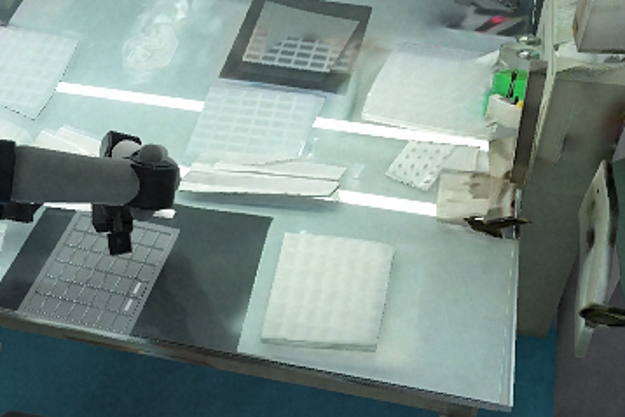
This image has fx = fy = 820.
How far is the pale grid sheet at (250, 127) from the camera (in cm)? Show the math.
Physical span ~ 26.4 cm
Opposite edges: (197, 122), (308, 133)
Span in the image = sqrt((308 - 197)**2 + (133 - 122)**2) = 112 px
Depth = focal length * physical span / span in the image = 820 * 26.4 / 112 = 193.3 cm
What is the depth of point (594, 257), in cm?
172.4
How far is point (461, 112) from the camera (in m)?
1.905
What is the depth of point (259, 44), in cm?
210.0
